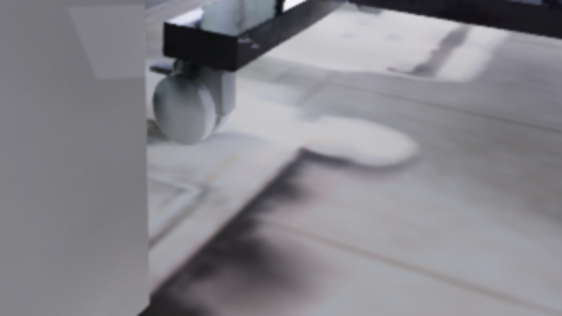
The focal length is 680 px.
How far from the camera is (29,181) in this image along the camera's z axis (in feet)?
0.880

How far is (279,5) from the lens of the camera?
63.0cm

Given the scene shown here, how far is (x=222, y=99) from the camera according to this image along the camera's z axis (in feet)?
1.973

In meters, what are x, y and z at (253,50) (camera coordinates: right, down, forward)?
(-0.024, -0.090, 0.572)

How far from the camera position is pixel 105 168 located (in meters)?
0.315

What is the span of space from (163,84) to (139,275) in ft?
0.894

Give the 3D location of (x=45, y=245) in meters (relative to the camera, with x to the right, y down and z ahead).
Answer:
(-0.102, 0.038, 0.288)

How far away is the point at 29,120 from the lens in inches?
10.21

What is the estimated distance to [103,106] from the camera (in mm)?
302

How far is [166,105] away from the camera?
614 mm

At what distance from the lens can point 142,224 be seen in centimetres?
36.1

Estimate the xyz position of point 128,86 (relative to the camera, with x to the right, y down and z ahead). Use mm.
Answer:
(-72, -34, 317)

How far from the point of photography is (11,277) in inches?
10.70

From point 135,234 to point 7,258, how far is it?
96 mm
